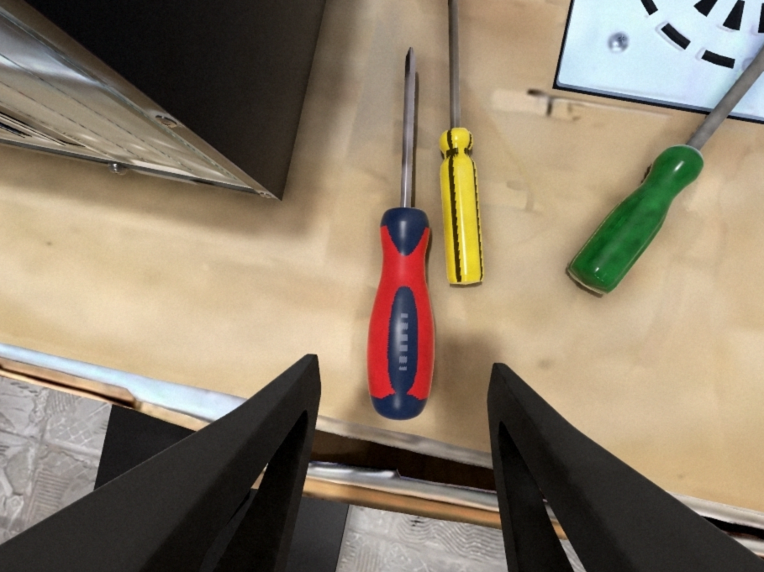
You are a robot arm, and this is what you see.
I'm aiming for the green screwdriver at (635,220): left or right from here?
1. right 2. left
1
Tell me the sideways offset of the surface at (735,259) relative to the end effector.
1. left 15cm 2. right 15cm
2
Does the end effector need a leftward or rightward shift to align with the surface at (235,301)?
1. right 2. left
2
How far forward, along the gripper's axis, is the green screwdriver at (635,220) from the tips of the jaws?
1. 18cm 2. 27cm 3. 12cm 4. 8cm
4
